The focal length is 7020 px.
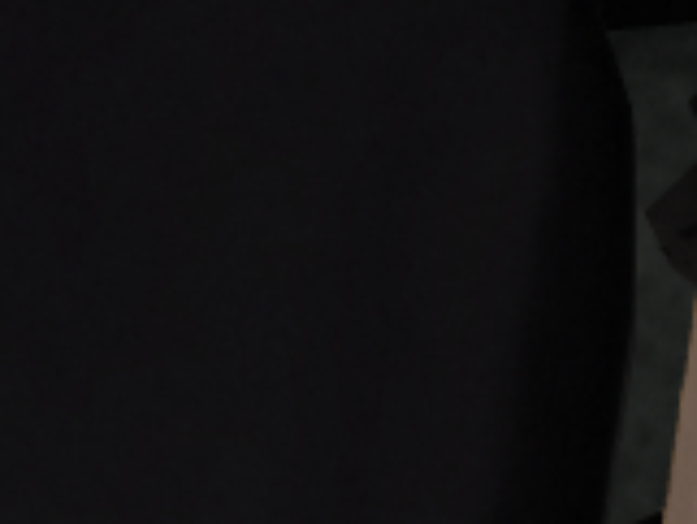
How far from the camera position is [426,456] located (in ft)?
6.531

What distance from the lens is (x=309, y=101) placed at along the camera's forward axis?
6.706 feet

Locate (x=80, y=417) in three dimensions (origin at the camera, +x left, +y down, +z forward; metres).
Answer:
(0.076, 0.044, 2.001)

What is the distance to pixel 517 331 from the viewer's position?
6.593 feet

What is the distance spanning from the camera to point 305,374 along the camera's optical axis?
200.3 cm

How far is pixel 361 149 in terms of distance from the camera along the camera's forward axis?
80.15 inches

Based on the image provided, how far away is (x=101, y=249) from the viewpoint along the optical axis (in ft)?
6.644

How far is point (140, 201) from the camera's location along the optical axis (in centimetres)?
203.2

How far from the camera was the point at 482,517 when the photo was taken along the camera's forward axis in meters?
1.983

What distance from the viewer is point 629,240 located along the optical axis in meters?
2.036
